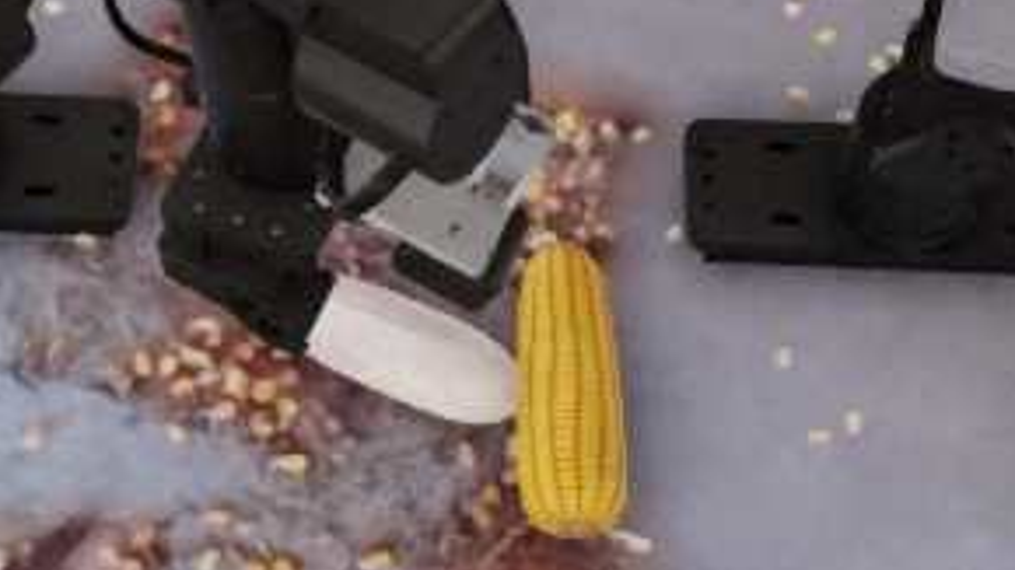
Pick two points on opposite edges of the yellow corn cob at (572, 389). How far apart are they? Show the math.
True span ≈ 4.3 cm
Opposite edges: (521, 389), (618, 389)
Span in pixels = 618 − 521 = 97 px
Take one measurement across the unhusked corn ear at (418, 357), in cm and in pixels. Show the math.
True span ≈ 4.5 cm
Opposite edges: (399, 401), (439, 311)
Span in pixels = √((439 − 399)² + (401 − 311)²) = 98 px
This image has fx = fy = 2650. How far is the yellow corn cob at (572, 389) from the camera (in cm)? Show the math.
Depth = focal length × true span ÷ span in pixels = 2650 × 4.3 ÷ 97 = 117.5 cm
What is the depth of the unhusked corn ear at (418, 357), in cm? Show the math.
Depth = focal length × true span ÷ span in pixels = 2650 × 4.5 ÷ 98 = 121.7 cm
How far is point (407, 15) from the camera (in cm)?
87.0
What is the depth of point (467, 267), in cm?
96.8
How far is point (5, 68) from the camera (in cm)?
116.7
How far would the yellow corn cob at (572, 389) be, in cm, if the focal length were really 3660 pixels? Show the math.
Depth = focal length × true span ÷ span in pixels = 3660 × 4.3 ÷ 97 = 162.2 cm
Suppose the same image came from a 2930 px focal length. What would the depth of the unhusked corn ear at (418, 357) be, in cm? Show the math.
Depth = focal length × true span ÷ span in pixels = 2930 × 4.5 ÷ 98 = 134.5 cm
